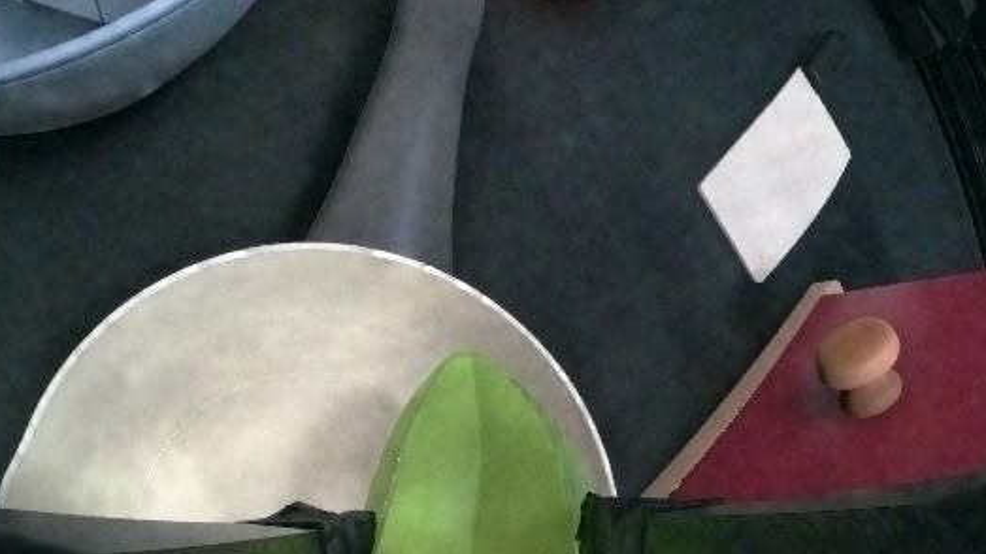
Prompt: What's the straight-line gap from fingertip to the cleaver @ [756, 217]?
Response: 154 mm, roughly.

